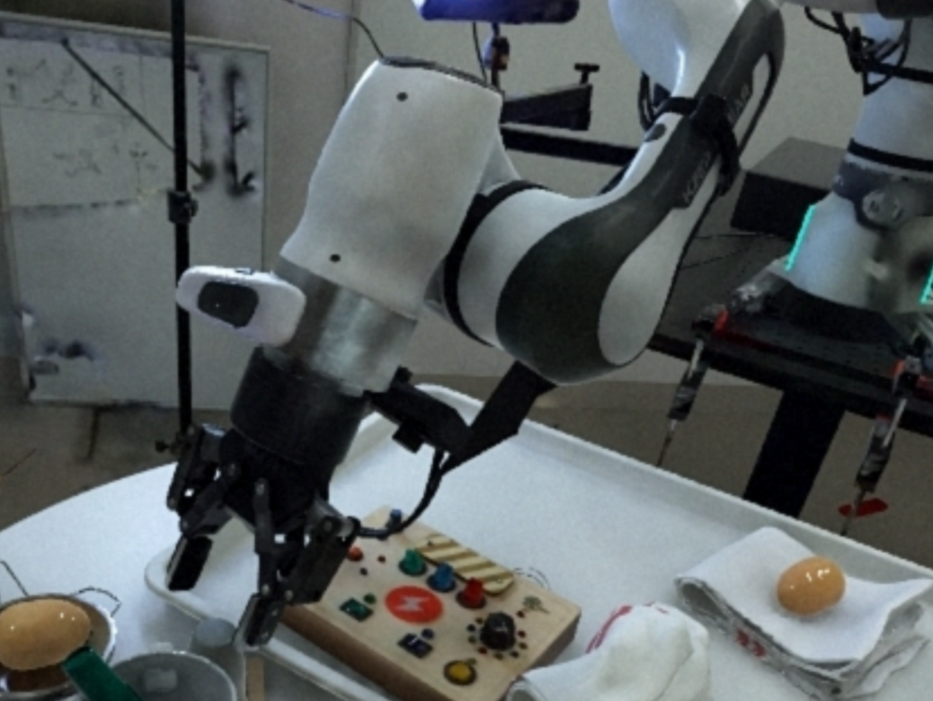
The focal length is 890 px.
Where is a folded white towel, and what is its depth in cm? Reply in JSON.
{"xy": [733, 575], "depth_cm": 74.9}
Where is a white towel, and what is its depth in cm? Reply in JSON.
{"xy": [641, 697], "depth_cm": 57.2}
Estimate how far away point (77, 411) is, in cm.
232.4
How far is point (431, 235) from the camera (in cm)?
47.8
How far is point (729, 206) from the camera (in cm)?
154.4
